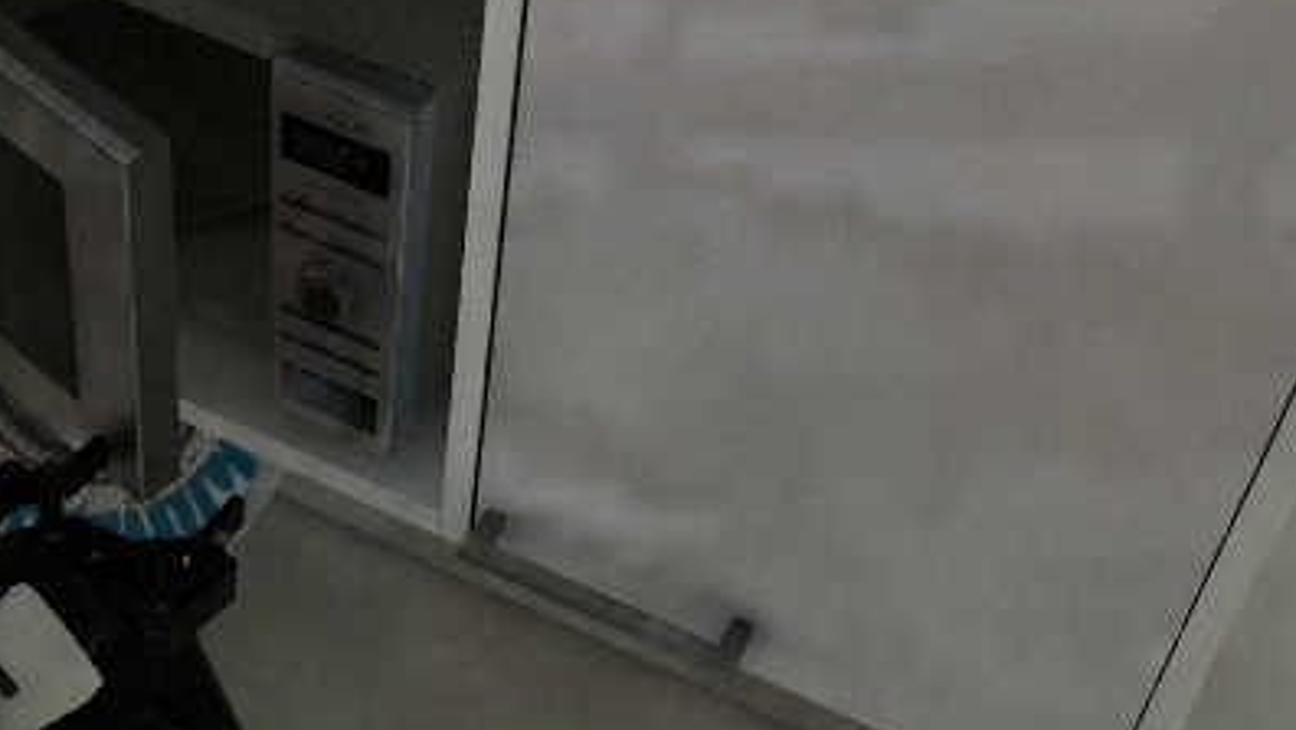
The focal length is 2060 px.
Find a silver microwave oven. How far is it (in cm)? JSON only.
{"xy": [371, 122], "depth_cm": 107.9}
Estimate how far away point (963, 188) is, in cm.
92.8
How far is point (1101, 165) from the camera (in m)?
0.890
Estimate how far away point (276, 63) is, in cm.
108.7
